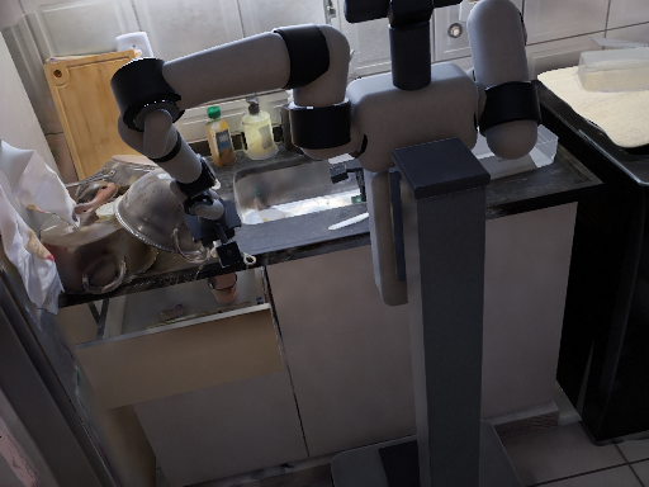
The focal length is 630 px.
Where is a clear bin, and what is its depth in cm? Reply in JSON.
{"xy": [606, 75], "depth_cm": 163.7}
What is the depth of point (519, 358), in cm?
180.1
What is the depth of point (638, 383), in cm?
174.1
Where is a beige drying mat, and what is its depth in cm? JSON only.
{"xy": [623, 122], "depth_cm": 151.2}
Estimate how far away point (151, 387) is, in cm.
139.1
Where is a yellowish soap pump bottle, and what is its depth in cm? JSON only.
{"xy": [265, 140], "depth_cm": 172.3}
